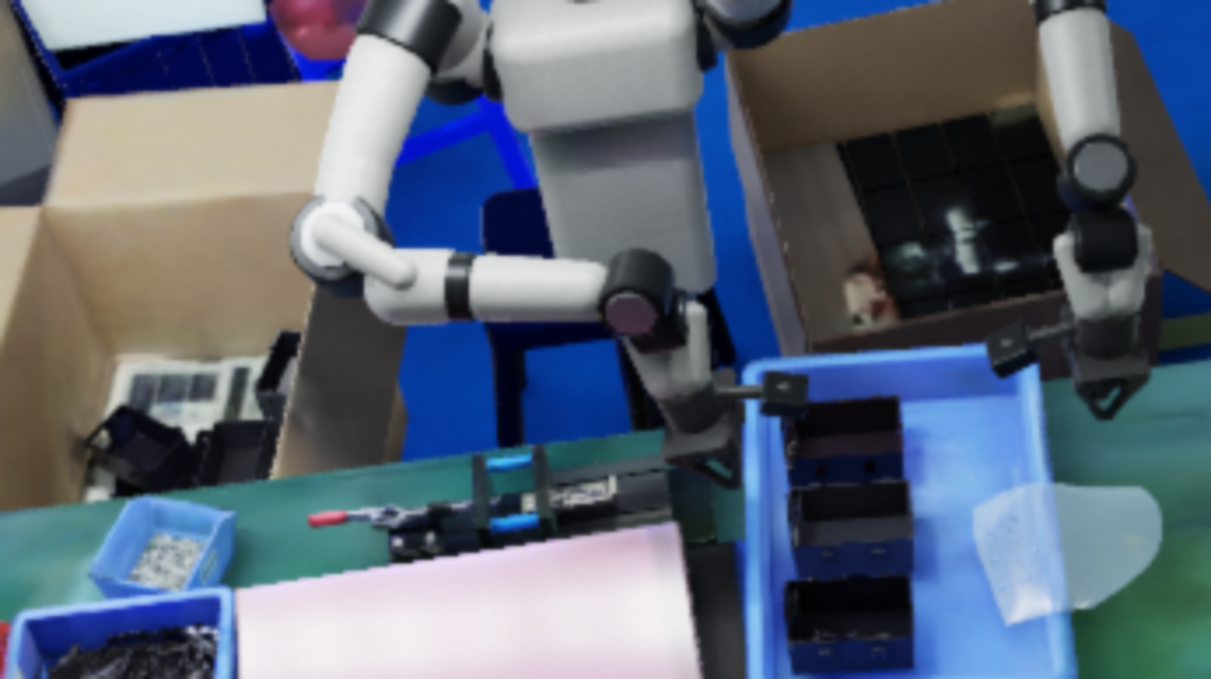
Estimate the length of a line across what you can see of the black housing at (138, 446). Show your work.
Physical size ≈ 14.0 cm
Endpoints: (98, 426), (185, 469)
Apparent size = √((185 - 98)² + (469 - 426)²) = 97 px
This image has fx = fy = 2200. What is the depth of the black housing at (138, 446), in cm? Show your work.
Depth = focal length · physical size / apparent size = 2200 · 14.0 / 97 = 317.5 cm
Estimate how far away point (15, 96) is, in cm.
363.1
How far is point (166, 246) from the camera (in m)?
3.04
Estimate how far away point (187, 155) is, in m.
3.02
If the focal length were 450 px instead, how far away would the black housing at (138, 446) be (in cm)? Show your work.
Depth = focal length · physical size / apparent size = 450 · 14.0 / 97 = 64.9 cm
